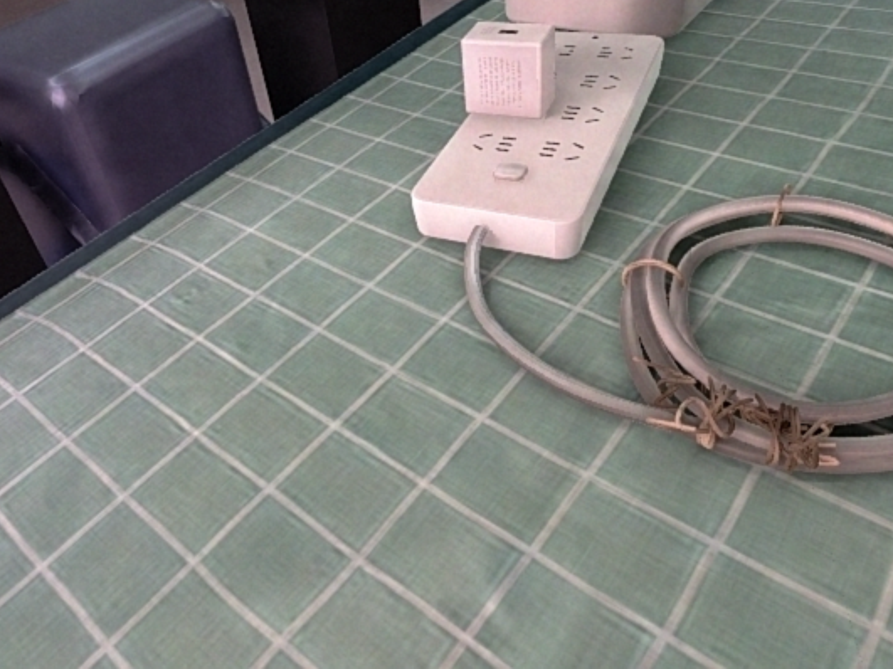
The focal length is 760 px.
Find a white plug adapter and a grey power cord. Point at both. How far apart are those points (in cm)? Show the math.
White plug adapter: at (495, 66), depth ~ 43.2 cm
Grey power cord: at (560, 382), depth ~ 31.3 cm
Offset in the image plane ~ 16.3 cm
Depth offset = 43.2 - 31.3 = 11.9 cm
Total distance = sqrt(offset in the image plane**2 + depth offset**2) = sqrt(16.3**2 + 11.9**2) = 20.2 cm
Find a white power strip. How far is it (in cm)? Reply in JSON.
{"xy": [587, 131], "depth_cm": 42.4}
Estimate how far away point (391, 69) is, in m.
0.592
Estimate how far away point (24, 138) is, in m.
0.691
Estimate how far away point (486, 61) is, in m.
0.433
